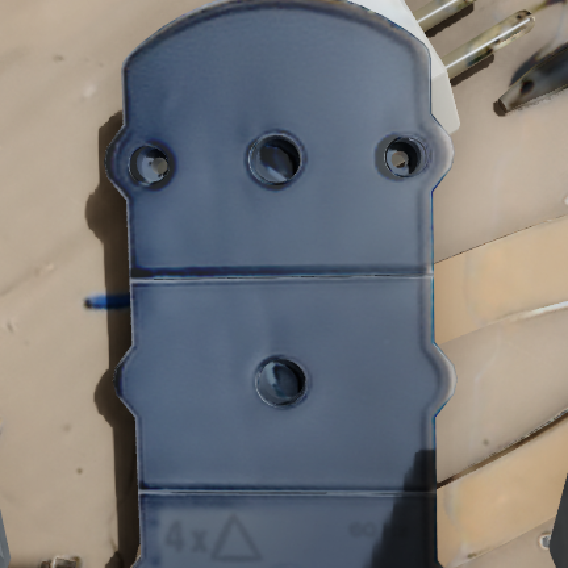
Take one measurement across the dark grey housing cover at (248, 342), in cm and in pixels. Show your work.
Physical size ≈ 4.6 cm
Endpoints: (131, 344), (434, 340)
Size in the image = √((434 − 131)² + (344 − 340)²) = 303 px
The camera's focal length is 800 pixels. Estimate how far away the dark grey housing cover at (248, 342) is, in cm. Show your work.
Distance = focal length × physical size ÷ size in the image = 800 × 4.6 ÷ 303 = 12.1 cm
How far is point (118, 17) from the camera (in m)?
0.15
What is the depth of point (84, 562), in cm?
14.9
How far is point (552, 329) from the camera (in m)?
0.15
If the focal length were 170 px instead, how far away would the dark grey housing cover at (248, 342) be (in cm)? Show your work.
Distance = focal length × physical size ÷ size in the image = 170 × 4.6 ÷ 303 = 2.6 cm
